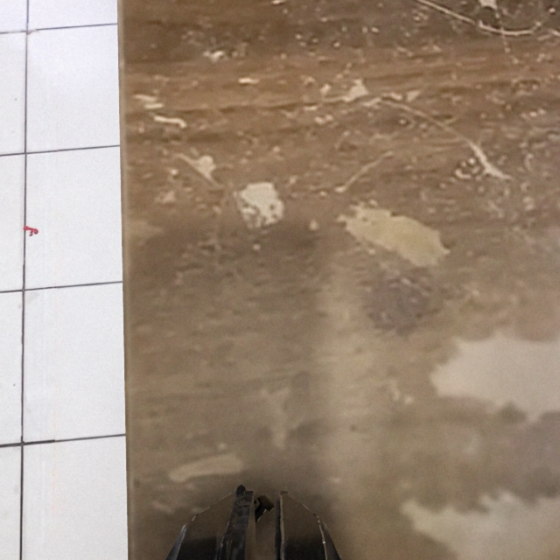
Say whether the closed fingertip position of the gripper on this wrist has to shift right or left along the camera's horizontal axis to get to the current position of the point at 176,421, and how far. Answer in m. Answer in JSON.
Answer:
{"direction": "left", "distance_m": 0.022}

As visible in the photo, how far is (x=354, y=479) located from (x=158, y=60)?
124mm

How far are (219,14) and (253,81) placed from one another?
24mm

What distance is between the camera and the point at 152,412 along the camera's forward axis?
105mm

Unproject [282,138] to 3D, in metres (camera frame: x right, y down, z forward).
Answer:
(0.001, -0.039, 0.117)

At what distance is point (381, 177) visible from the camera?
11.6 centimetres

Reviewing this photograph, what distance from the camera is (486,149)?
4.62 inches

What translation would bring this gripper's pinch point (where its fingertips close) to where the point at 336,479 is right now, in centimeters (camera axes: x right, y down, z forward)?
(1.7, -0.2, 0.6)

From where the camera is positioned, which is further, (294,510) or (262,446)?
(262,446)

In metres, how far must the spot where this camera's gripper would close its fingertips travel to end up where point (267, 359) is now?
0.032

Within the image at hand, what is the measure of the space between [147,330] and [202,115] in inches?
2.39

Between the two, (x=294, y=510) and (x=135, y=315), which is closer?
(x=294, y=510)

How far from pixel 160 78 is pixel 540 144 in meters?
0.108

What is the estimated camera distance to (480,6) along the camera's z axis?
0.125 meters

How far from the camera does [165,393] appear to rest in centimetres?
10.5

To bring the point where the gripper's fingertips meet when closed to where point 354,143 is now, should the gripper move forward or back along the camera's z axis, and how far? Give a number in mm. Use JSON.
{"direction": "forward", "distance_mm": 21}

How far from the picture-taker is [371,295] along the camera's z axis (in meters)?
0.110

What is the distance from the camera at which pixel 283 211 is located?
0.114 metres

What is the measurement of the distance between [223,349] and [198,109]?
6.7 cm

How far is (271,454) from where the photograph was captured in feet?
0.338

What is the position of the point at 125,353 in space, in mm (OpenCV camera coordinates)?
(-39, 19, 107)

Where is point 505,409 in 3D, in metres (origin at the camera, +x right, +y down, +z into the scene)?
(0.056, 0.032, 0.105)

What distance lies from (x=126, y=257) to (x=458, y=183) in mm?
91

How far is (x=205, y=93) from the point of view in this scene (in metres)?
0.119
